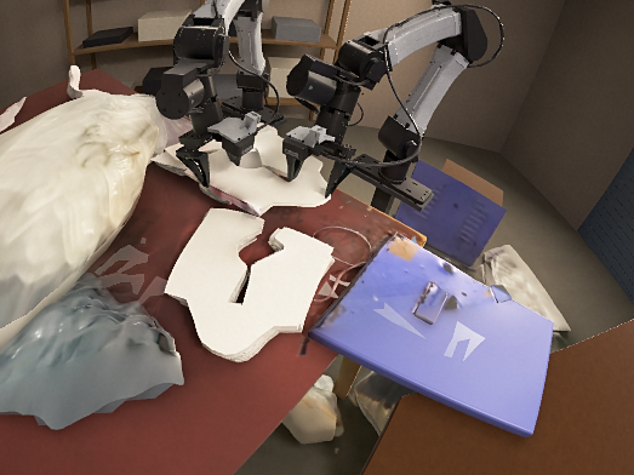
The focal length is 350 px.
In the actual world, the light blue rectangular slab located at x=514, y=398 is how far from point x=167, y=92?
[A] 1.337 meters [B] 0.695 meters [C] 2.572 meters [D] 0.361 meters
Answer: B
What distance separates point x=452, y=39 from the camera?
[A] 0.095 meters [B] 0.174 meters [C] 0.318 meters [D] 0.582 meters
Answer: D
distance camera the light blue rectangular slab located at x=514, y=398
[A] 1.499 meters [B] 0.439 meters [C] 0.811 meters [D] 2.772 meters
Answer: B
Need to know how much deeper point x=377, y=413 is than point x=241, y=165.
[A] 0.864 meters [B] 0.204 meters [C] 0.420 meters
Answer: C
how far is point x=377, y=413 from point x=452, y=39 in real life
[A] 1.150 meters [B] 2.197 meters
Answer: A
Estimate, in the real 3D scene, the distance from point x=285, y=238 to point x=79, y=286.
[A] 0.358 meters [B] 0.191 meters
Answer: A
Quick one: depth of point x=79, y=286?
[A] 0.468 meters [B] 0.120 meters [C] 0.237 meters
Answer: A
Which is nearer to us in this shot, point x=285, y=238 or point x=167, y=92?
[A] point x=285, y=238 [B] point x=167, y=92
Answer: B
